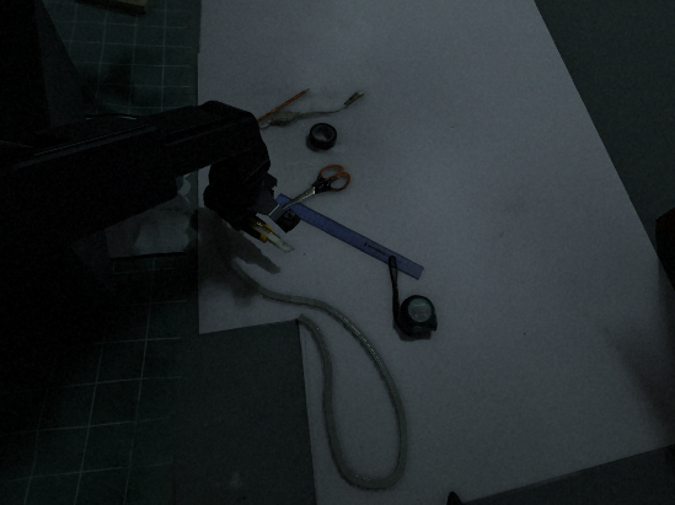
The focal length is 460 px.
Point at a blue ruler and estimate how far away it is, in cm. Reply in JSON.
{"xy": [323, 224], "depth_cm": 88.3}
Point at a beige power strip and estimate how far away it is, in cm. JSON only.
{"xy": [139, 4], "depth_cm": 102.9}
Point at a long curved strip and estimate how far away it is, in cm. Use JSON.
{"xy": [327, 413], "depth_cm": 71.9}
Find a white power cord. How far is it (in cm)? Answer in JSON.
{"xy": [284, 116], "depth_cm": 97.0}
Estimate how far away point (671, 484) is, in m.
0.790
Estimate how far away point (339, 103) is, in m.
1.044
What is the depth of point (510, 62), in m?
1.249
